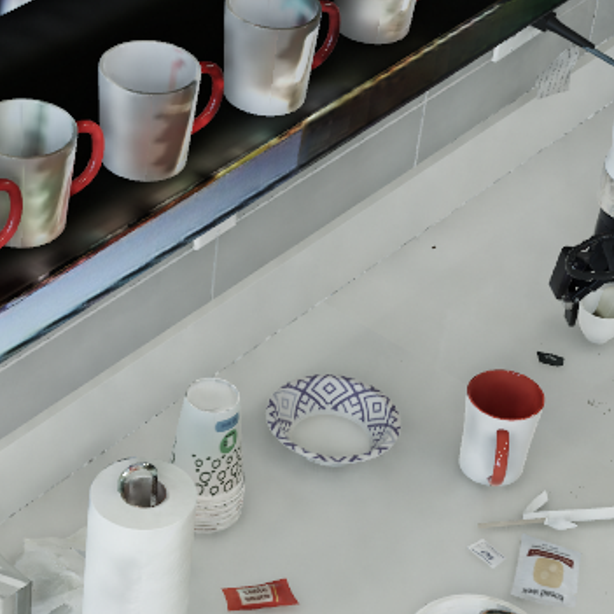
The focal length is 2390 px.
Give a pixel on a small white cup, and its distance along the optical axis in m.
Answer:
(597, 334), 2.945 m

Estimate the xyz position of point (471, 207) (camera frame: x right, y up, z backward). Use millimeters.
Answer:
(218, 132, -3173)

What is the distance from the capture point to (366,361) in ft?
9.50

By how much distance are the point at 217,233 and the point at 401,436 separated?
32.7cm

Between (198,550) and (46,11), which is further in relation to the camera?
(198,550)

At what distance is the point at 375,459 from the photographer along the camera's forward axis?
2755 mm

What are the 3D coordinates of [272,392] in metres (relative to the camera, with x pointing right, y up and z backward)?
(-0.041, -0.101, -2.829)

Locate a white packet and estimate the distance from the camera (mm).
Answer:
(537, 560), 2633 mm

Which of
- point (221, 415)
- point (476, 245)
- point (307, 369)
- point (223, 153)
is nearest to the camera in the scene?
point (223, 153)

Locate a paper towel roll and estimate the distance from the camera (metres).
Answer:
[118,586], 2.200 metres

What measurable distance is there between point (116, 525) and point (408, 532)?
584mm

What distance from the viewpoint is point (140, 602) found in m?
2.21

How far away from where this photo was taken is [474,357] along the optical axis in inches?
115.03

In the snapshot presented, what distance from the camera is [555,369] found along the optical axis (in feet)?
9.58

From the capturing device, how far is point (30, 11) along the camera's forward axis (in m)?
2.18

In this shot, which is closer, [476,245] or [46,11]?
[46,11]

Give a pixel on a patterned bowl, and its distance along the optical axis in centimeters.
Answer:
(334, 427), 278.9 centimeters

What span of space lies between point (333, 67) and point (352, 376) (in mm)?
766

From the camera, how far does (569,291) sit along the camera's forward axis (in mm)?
2705

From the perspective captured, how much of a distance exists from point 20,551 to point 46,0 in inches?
26.14

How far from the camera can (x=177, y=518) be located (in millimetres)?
2169
